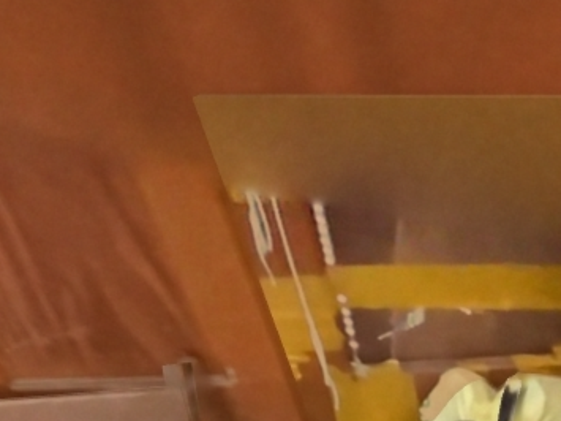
For pixel [463, 292] and pixel [318, 369], which is farther from the camera? pixel [318, 369]
If I drew a straight line from pixel [422, 328] to pixel [463, 292], how long would it be, in mm? Digits only. 51
How far apart are pixel [318, 369] and pixel [545, 315] in real space, point to point, in mm? Digits only. 208
Give me the depth of pixel [394, 138]. Give it in mm. Digits only. 406
How far away does pixel [495, 356] sit from the point where this was shot, in mm? Digits only. 451
From where this photo was taken, how far away is pixel [545, 315], in mm? Digits only. 419
I'd like to know the distance between pixel [495, 356] and pixel [394, 138]. Give it in mm. Digits only. 205
